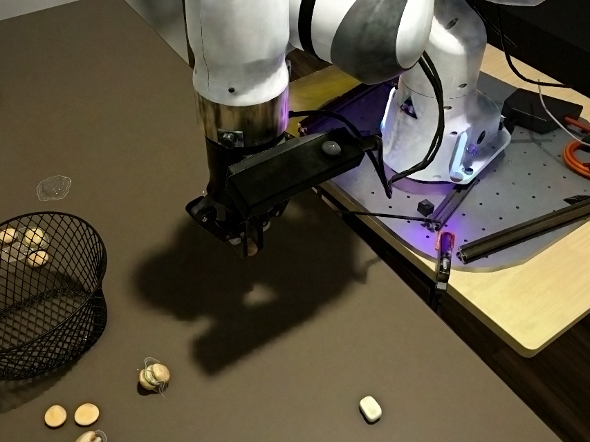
Q1. I'd like to know the distance between the small clear plastic wrapper seen at 51,188 and pixel 196,231.
A1. The straight-line distance between the small clear plastic wrapper seen at 51,188 and pixel 196,231 is 8.7 inches.

Q2. dist pixel 404,423 to pixel 151,48?
A2. Going straight from pixel 404,423 to pixel 151,48 covers 33.4 inches.

Q3. What is the distance between the camera and the small clear plastic wrapper seen at 51,188?
A3. The range from the camera to the small clear plastic wrapper seen at 51,188 is 36.2 inches.

Q4. If I'm looking through this camera, how far away is pixel 151,48?
A4. From the lens, pixel 151,48 is about 48.1 inches away.

Q5. Say whether pixel 196,231 is located less than 20 inches from the camera that shot this.
A5. no

Q6. How far does pixel 499,407 lie from the point of view of this shot?
A6. From the viewpoint of this photo, pixel 499,407 is 27.9 inches away.

